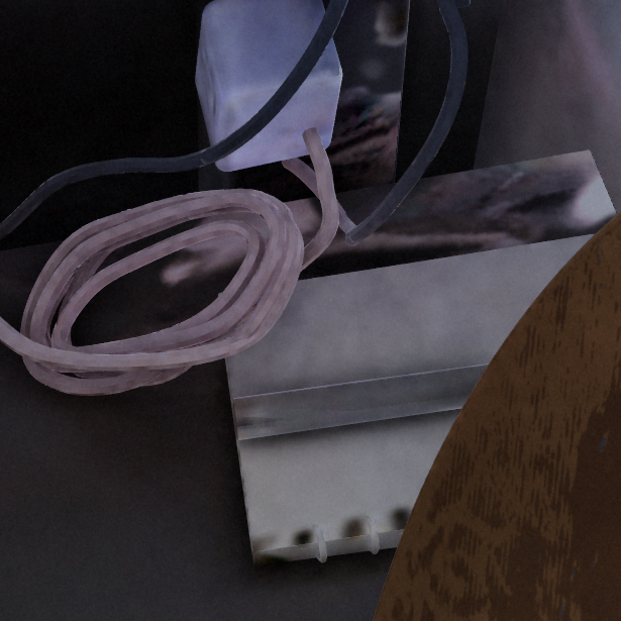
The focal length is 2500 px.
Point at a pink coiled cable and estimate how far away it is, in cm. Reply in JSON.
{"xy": [78, 261], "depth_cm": 61.1}
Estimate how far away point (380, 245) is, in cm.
64.8
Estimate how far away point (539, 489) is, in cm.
44.6
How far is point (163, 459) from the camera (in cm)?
60.5
